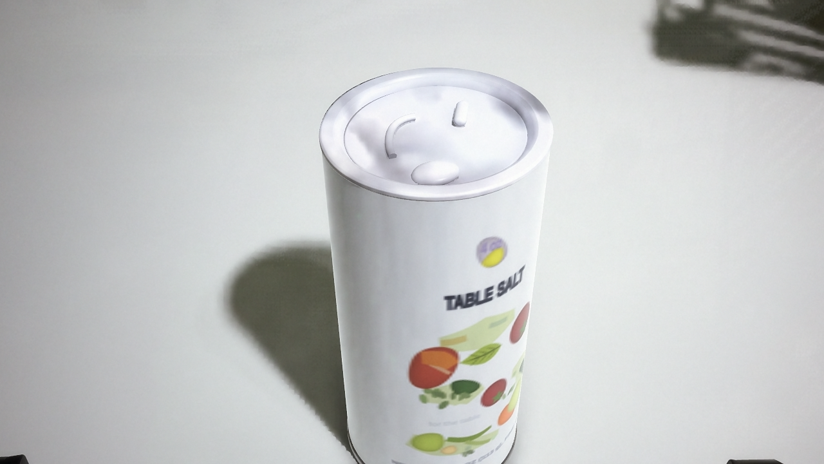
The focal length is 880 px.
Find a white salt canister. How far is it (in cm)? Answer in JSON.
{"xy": [434, 321], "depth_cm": 16.2}
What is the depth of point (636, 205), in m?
0.282
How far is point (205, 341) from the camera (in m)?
0.241
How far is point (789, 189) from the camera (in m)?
0.287
